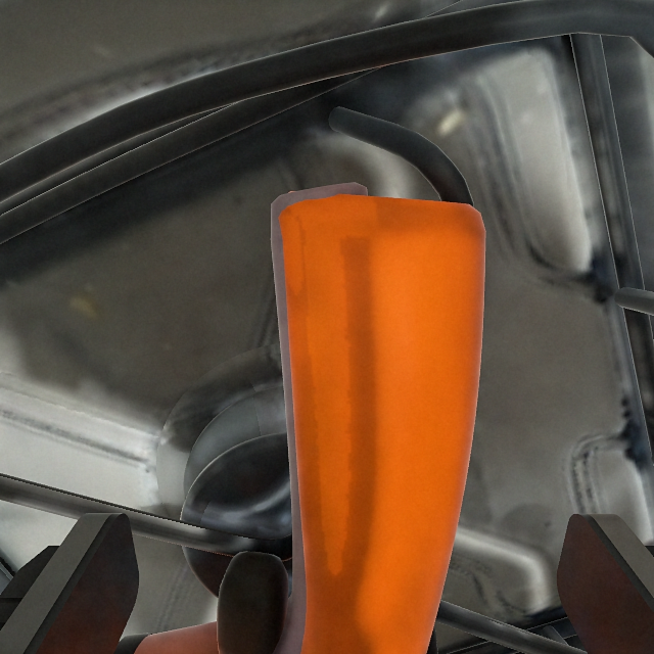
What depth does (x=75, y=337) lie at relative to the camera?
0.136 meters

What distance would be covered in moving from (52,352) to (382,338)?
4.53 inches

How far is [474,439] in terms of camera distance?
15.2 centimetres

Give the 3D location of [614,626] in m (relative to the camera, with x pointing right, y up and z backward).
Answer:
(0.046, -0.048, -0.073)

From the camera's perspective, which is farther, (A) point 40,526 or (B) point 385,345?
(A) point 40,526

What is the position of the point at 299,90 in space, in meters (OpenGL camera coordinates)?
(-0.006, 0.057, -0.108)

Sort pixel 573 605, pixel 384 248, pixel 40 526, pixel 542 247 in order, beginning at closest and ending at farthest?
1. pixel 384 248
2. pixel 573 605
3. pixel 542 247
4. pixel 40 526

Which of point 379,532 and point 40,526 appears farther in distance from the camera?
point 40,526

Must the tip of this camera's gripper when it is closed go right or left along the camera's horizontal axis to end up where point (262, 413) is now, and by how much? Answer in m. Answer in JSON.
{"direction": "left", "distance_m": 0.023}

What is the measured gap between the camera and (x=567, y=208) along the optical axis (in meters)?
0.127

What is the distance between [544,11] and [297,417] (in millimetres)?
77

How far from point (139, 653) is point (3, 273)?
0.109 meters

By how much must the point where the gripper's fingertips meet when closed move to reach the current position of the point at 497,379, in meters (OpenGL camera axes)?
(0.050, 0.025, -0.050)

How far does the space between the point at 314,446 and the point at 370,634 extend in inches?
1.48

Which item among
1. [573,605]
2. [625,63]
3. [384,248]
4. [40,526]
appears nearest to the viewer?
[384,248]

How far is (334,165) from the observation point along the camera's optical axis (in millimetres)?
121

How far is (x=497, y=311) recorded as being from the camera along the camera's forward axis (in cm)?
13.6

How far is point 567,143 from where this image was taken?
0.121 m

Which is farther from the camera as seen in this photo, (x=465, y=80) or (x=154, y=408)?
(x=154, y=408)

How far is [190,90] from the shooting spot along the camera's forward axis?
8.0 cm

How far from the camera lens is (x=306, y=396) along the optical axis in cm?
7.2

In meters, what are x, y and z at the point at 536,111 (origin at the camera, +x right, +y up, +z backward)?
(0.055, 0.056, -0.118)

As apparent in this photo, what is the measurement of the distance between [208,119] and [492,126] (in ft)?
0.238

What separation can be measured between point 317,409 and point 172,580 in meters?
0.139

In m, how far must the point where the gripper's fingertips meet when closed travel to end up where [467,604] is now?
0.119

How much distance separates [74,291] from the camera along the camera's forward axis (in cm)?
13.1

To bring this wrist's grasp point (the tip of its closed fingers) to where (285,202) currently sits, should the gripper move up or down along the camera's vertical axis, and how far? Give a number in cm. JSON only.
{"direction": "up", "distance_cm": 6.0}
